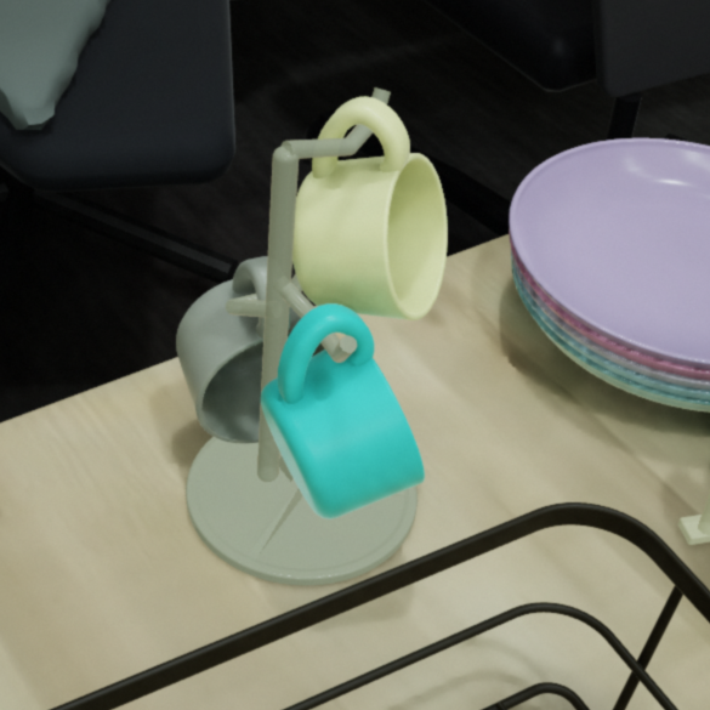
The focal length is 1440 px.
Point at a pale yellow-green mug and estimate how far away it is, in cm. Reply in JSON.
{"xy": [376, 253], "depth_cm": 51.3}
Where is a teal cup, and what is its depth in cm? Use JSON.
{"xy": [365, 456], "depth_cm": 51.8}
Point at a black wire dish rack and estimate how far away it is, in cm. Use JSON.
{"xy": [151, 682], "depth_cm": 40.9}
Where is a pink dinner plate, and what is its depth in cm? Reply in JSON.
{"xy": [670, 367], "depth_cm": 61.2}
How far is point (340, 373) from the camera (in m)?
0.52
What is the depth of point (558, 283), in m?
0.67
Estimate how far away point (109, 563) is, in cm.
55.8
